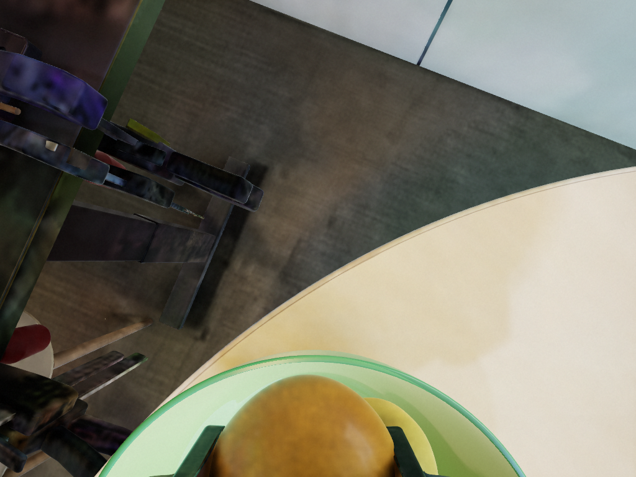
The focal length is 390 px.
Give me the range from the camera to the point at (315, 406). (in centimetres)
11.2
How far does the camera sit from the point at (553, 333), in centimetres?
20.3
Along the viewing direction, how far away is the point at (122, 238), in centimetres?
64.6
For this image, determine the depth of the point at (213, 442). (in centimetres)
12.1
